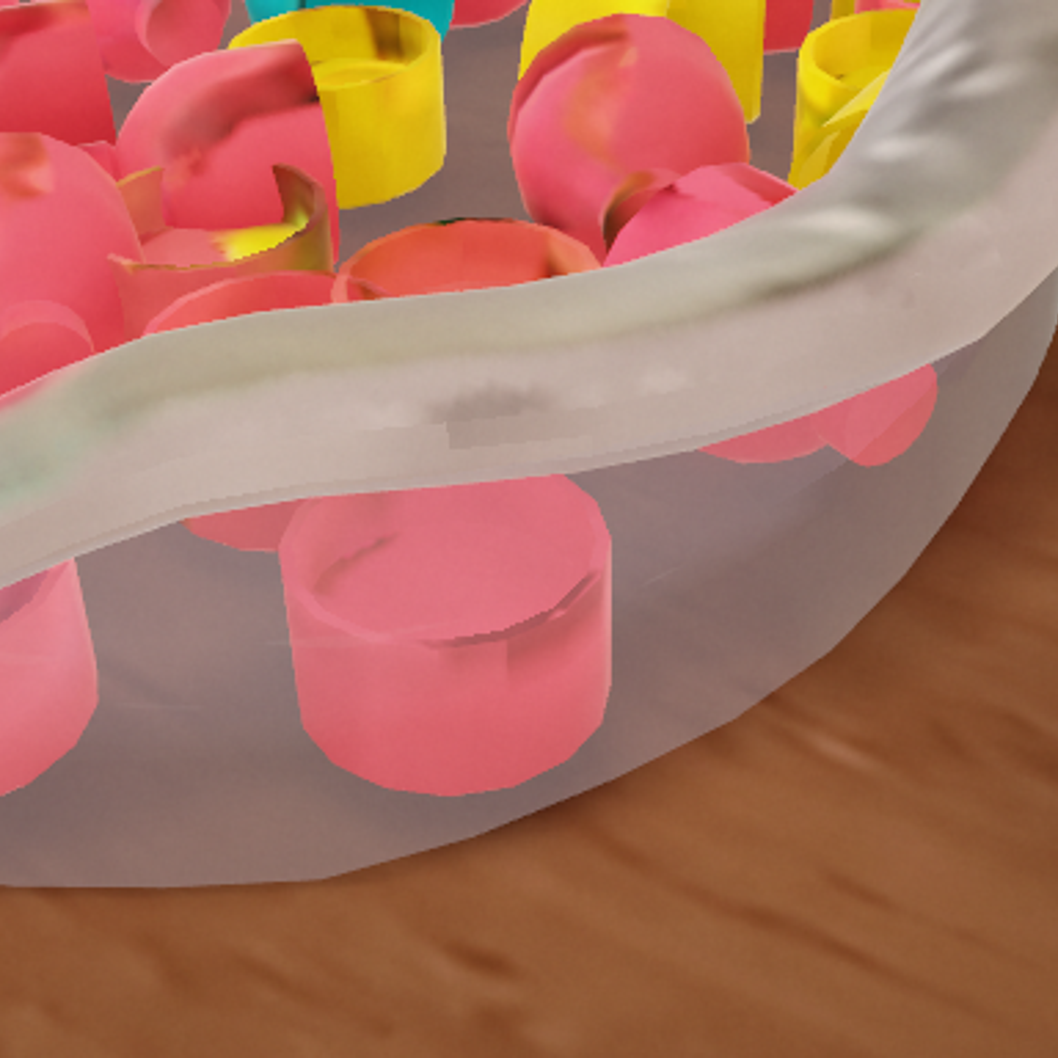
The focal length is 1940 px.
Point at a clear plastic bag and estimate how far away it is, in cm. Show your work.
Location: (811, 400)
Edge pixels: (341, 303), (514, 821)
Size in the image = sqrt((514 - 341)**2 + (821 - 303)**2) = 546 px
True size ~ 4.5 cm
Depth = focal length * true size / size in the image = 1940 * 4.5 / 546 = 16.0 cm
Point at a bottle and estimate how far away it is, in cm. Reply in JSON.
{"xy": [241, 97], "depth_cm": 22.6}
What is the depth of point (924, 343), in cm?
17.4
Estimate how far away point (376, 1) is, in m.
0.286
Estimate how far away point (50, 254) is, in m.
0.206
